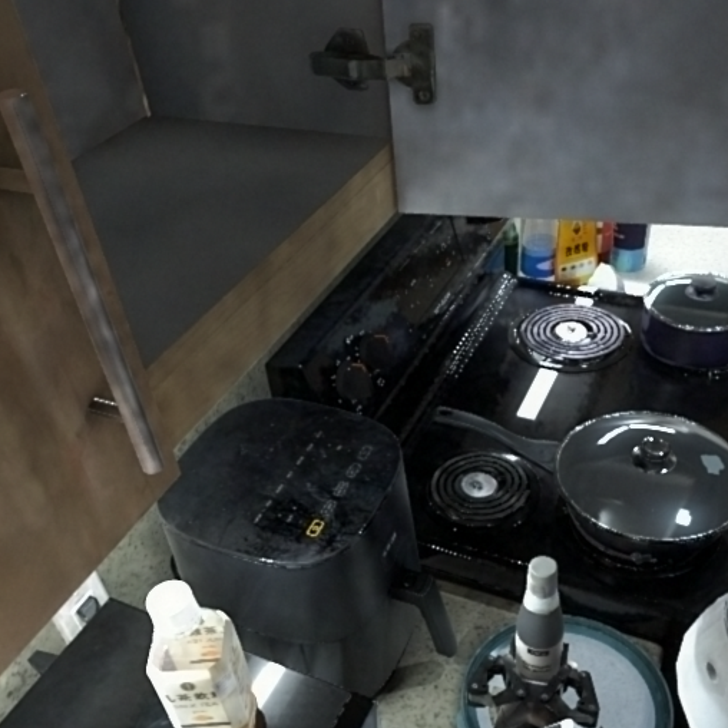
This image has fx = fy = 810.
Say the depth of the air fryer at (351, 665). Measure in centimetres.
Seen from the camera, the air fryer at (351, 665) lies at a depth of 94.0 centimeters.

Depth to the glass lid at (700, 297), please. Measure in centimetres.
The glass lid at (700, 297) has a depth from the camera of 138.4 centimeters.

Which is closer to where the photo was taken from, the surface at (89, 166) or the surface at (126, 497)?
The nearer to the camera, of the surface at (89, 166) and the surface at (126, 497), is the surface at (126, 497).

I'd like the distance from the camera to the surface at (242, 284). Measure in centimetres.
From the viewpoint of this photo, the surface at (242, 284) is 58.7 centimeters away.

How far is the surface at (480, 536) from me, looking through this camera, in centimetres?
Relative to the camera, the surface at (480, 536) sits at a depth of 114.8 centimeters.

